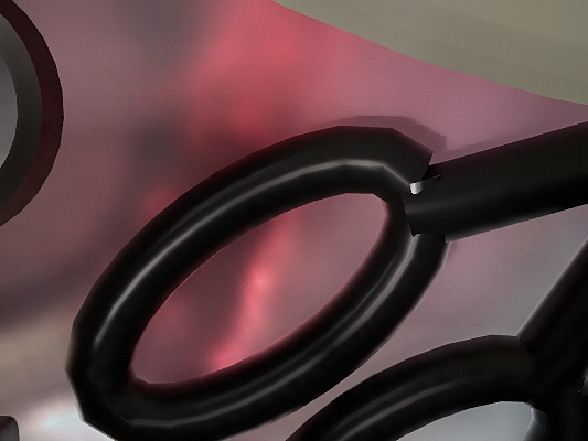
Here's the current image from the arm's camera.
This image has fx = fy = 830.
Report the point-to-point distance between the black handled scissors at (544, 180) and point (423, 416). In m, please. Round it.
Just about 0.04 meters.

Estimate the camera's range to point (20, 75). In m, please. Round it.
Roughly 0.12 meters.

Measure the straight-line distance from point (20, 75) to point (364, 428). In m, please. Round it.
Somewhere around 0.07 meters.

Let me know the depth of point (389, 239). In m, please. Round it.
Estimated at 0.12 meters.

how far away is point (196, 434) from point (19, 175)
In m, please. Round it.
Straight line: 0.05 meters.

camera to point (196, 434) distance pls
In m, please. Round it.
The depth is 0.12 meters.

I'm wondering how far point (74, 325) is from point (389, 239). In m, please. Round it.
Approximately 0.05 meters.

depth of the black handled scissors at (544, 180)
In m, please. Round it.
I'd say 0.11 meters.

